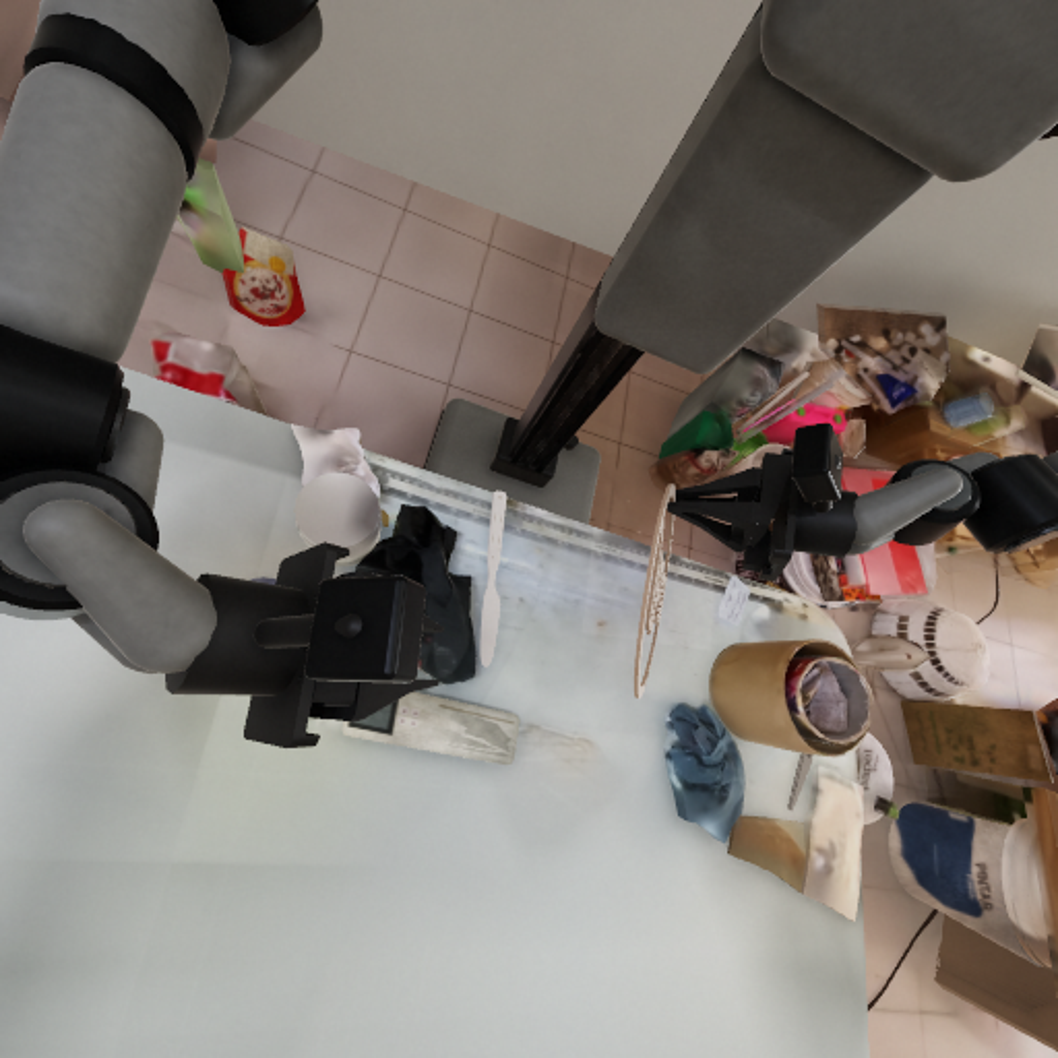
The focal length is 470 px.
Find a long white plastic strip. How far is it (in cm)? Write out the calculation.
Location: (496, 527)
Opposite edges: (487, 667), (497, 492)
Size in pixels = sqrt((497 - 487)^2 + (667 - 492)^2) = 175 px
Real size: about 19.0 cm
Distance = focal length * real size / size in pixels = 470 * 19.0 / 175 = 51.0 cm
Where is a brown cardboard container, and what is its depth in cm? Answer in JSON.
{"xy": [761, 682], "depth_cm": 48.0}
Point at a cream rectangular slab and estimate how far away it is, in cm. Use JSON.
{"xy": [835, 848], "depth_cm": 52.4}
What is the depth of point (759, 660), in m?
0.500
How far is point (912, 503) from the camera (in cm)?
35.5
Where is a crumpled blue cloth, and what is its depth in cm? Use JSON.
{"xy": [697, 778], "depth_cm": 48.8}
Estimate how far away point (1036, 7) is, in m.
0.245
